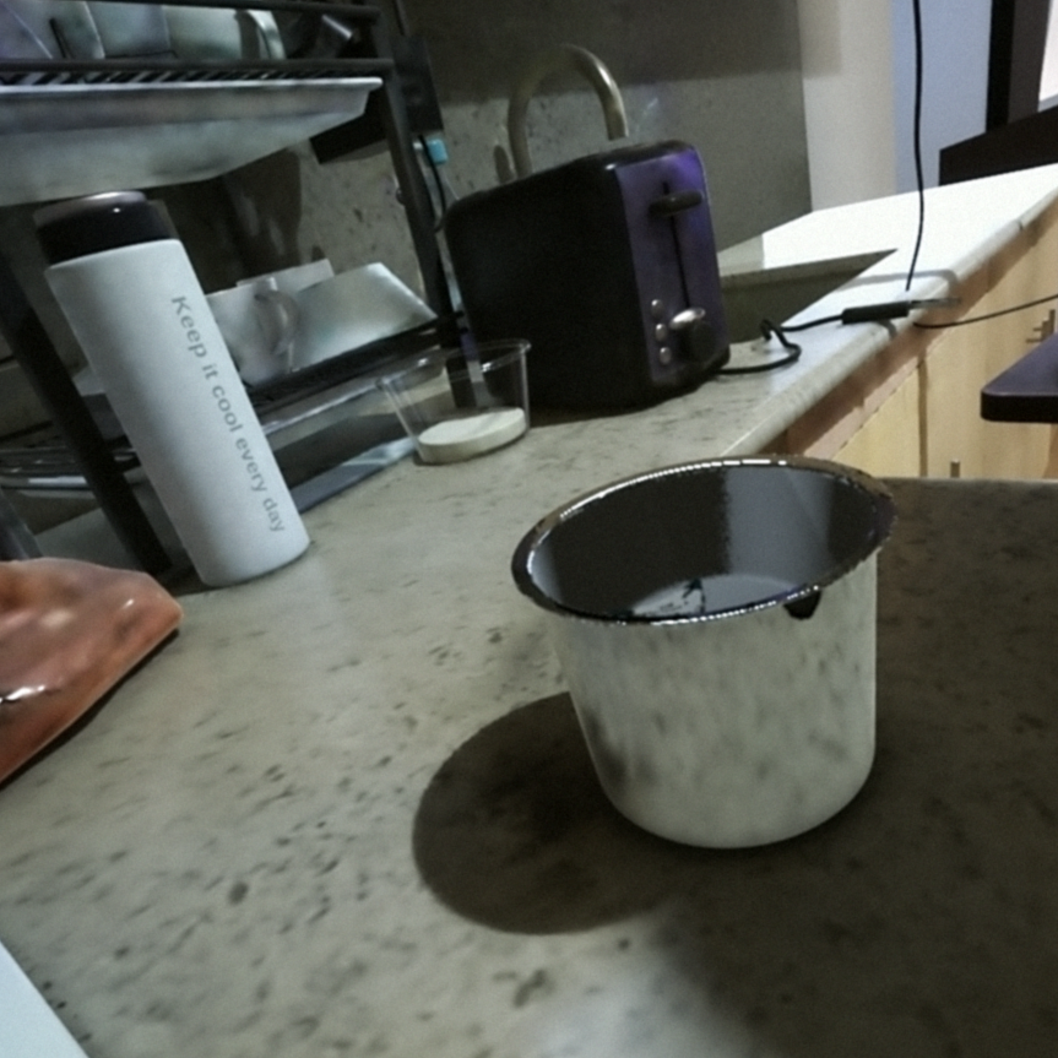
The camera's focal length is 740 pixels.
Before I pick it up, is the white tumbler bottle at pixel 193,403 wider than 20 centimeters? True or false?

False.

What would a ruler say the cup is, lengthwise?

12.0 centimeters.

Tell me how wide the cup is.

8.4 centimeters.

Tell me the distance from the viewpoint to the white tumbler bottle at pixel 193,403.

42.6 centimeters.

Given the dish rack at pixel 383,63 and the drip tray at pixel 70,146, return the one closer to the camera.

The drip tray.

